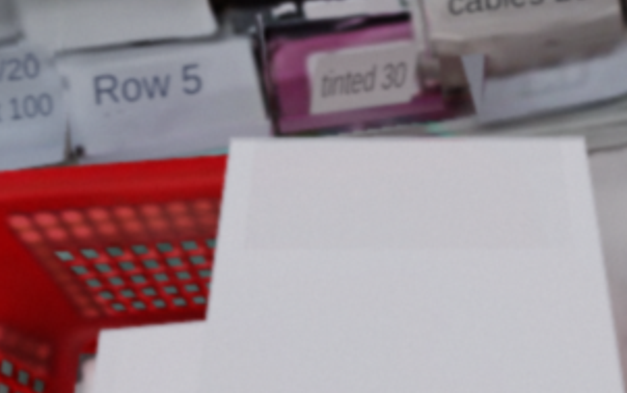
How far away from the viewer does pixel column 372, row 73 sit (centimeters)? It's 30 cm away.
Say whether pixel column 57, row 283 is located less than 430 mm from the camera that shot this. yes
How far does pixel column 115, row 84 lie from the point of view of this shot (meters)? Estimated at 0.30 m.
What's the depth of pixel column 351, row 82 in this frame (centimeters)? 30 cm or so.
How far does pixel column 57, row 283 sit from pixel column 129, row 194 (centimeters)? Just about 6 cm.
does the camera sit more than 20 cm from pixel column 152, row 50 yes
